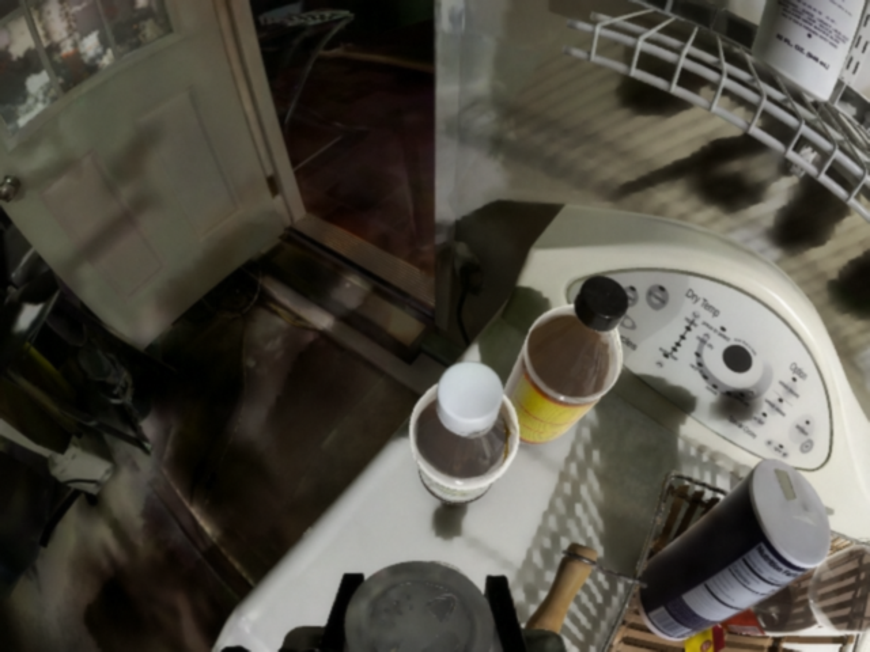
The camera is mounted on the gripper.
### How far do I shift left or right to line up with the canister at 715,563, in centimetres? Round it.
right: 18 centimetres

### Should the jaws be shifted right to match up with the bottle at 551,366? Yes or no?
yes

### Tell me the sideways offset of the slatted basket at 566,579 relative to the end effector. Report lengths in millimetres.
right: 74 millimetres

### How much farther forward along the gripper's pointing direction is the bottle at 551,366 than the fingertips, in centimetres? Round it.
12 centimetres

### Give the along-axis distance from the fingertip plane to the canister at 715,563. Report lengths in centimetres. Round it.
4 centimetres

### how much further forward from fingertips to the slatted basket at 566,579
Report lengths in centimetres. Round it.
5 centimetres

